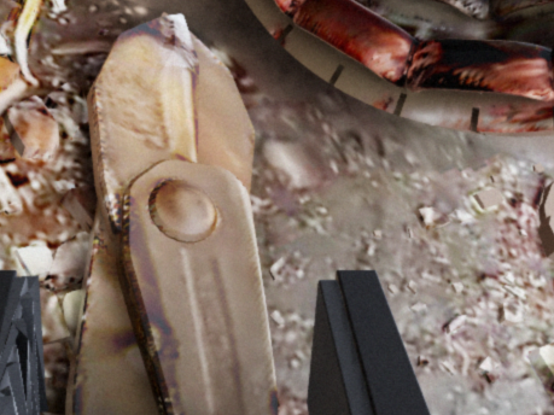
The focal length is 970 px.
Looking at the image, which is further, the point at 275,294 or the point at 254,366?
the point at 275,294

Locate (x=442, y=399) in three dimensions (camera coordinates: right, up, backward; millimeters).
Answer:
(35, -42, -213)

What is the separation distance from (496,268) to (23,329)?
135 mm

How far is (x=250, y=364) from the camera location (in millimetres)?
182

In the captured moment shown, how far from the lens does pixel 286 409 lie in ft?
0.643

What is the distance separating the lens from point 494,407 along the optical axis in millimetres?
218

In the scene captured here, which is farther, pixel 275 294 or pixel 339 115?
pixel 339 115

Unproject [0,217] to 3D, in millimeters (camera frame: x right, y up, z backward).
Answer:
(-56, -2, -192)

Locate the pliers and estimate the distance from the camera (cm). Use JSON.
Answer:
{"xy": [173, 186], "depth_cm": 19.3}

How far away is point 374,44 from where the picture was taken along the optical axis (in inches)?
8.48

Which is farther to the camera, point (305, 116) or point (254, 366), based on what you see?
point (305, 116)

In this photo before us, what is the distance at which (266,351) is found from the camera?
184 mm

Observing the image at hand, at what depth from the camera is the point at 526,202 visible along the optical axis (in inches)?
10.15

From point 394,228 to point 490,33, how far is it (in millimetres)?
50

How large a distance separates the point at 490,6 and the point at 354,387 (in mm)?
106

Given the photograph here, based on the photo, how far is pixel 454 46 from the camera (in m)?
0.209

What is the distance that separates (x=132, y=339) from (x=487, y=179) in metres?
0.115

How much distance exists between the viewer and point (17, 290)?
0.488 ft
